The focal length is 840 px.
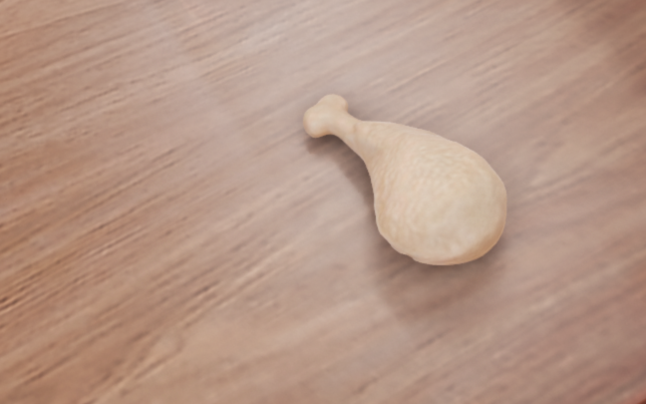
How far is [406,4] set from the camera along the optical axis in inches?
14.59

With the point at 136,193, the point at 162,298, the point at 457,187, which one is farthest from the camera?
the point at 136,193

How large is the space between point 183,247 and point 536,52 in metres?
0.169

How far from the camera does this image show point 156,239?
0.325 meters

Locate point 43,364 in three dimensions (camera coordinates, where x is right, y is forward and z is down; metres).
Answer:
(-0.101, 0.304, 0.058)

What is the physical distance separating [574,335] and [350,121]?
0.116 meters

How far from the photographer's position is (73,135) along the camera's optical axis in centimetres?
34.8

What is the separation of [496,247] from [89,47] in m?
0.194

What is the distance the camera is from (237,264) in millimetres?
318

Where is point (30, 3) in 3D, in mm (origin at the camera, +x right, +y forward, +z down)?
(-131, 380, -89)

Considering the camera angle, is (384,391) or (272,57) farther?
(272,57)

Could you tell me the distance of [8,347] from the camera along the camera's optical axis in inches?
12.12

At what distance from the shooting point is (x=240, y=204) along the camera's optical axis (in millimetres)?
330

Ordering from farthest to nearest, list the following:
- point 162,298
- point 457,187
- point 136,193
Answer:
point 136,193
point 162,298
point 457,187

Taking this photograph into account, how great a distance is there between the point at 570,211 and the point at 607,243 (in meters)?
0.018

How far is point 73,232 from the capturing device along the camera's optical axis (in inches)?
12.89

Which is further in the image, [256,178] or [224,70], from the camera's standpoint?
[224,70]

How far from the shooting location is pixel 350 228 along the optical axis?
323 millimetres

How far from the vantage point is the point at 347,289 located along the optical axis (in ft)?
1.023

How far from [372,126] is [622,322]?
11.6cm

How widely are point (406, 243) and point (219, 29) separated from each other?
0.141 meters

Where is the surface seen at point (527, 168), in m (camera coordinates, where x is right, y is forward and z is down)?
(0.081, 0.331, -0.013)

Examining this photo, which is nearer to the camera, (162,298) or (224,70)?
(162,298)
